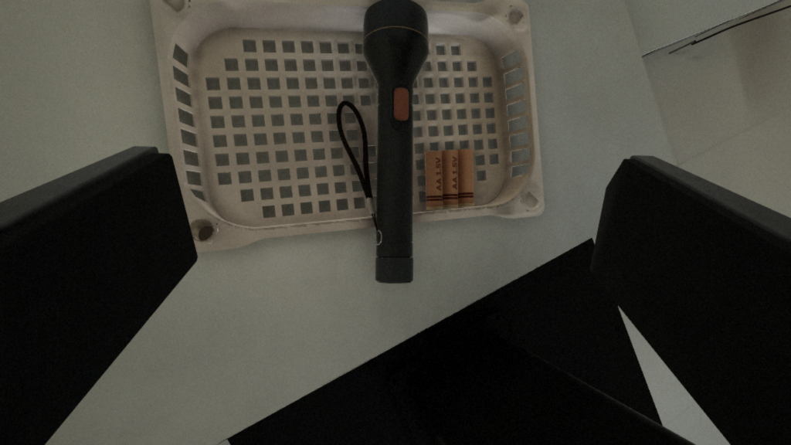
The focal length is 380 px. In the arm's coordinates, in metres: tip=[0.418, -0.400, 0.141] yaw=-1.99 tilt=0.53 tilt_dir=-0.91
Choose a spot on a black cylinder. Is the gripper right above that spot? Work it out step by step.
Black cylinder: at (390, 270)
Where the gripper would land: (310, 213)
Offset right in the picture ≈ 0.051 m
Offset up in the picture ≈ -0.039 m
Picture right, in the arm's axes = (cos(yaw), sin(yaw)) = (cos(-1.99), sin(-1.99)) = (-0.407, -0.913)
Picture up, in the arm's axes = (-sin(yaw), cos(yaw)) = (0.913, -0.407)
Move = offset right × picture right + offset up × picture up = 0.051 × (-0.407, -0.913) + (-0.039) × (0.913, -0.407) = (-0.056, -0.031) m
Goal = tip + move = (0.418, -0.400) + (-0.056, -0.031) = (0.362, -0.431) m
Length of the move = √((-0.056)² + (-0.031)²) = 0.064 m
Lined up (within 0.02 m)? 0.064 ≥ 0.02, so no
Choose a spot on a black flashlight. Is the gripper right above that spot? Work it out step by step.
Black flashlight: at (399, 26)
Where the gripper would land: (310, 213)
Offset right in the picture ≈ 0.055 m
Offset up in the picture ≈ 0.132 m
Picture right, in the arm's axes = (cos(yaw), sin(yaw)) = (cos(-1.99), sin(-1.99)) = (-0.407, -0.913)
Picture up, in the arm's axes = (-sin(yaw), cos(yaw)) = (0.913, -0.407)
Move = offset right × picture right + offset up × picture up = 0.055 × (-0.407, -0.913) + 0.132 × (0.913, -0.407) = (0.098, -0.104) m
Goal = tip + move = (0.418, -0.400) + (0.098, -0.104) = (0.516, -0.504) m
Length of the move = √(0.098² + (-0.104)²) = 0.143 m
Lined up (within 0.02 m)? 0.143 ≥ 0.02, so no
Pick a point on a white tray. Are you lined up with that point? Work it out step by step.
White tray: at (212, 22)
Where the gripper would land: (310, 213)
Offset right in the picture ≈ -0.071 m
Offset up in the picture ≈ 0.134 m
Picture right, in the arm's axes = (cos(yaw), sin(yaw)) = (cos(-1.99), sin(-1.99)) = (-0.407, -0.913)
Picture up, in the arm's axes = (-sin(yaw), cos(yaw)) = (0.913, -0.407)
Move = offset right × picture right + offset up × picture up = -0.071 × (-0.407, -0.913) + 0.134 × (0.913, -0.407) = (0.151, 0.010) m
Goal = tip + move = (0.418, -0.400) + (0.151, 0.010) = (0.569, -0.390) m
Length of the move = √(0.151² + 0.010²) = 0.151 m
Lined up (within 0.02 m)? 0.151 ≥ 0.02, so no
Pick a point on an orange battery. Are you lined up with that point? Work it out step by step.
Orange battery: at (429, 163)
Where the gripper would land: (310, 213)
Offset right in the picture ≈ 0.096 m
Offset up in the picture ≈ 0.044 m
Picture right, in the arm's axes = (cos(yaw), sin(yaw)) = (cos(-1.99), sin(-1.99)) = (-0.407, -0.913)
Picture up, in the arm's axes = (-sin(yaw), cos(yaw)) = (0.913, -0.407)
Move = offset right × picture right + offset up × picture up = 0.096 × (-0.407, -0.913) + 0.044 × (0.913, -0.407) = (0.001, -0.106) m
Goal = tip + move = (0.418, -0.400) + (0.001, -0.106) = (0.419, -0.506) m
Length of the move = √(0.001² + (-0.106)²) = 0.106 m
Lined up (within 0.02 m)? 0.106 ≥ 0.02, so no
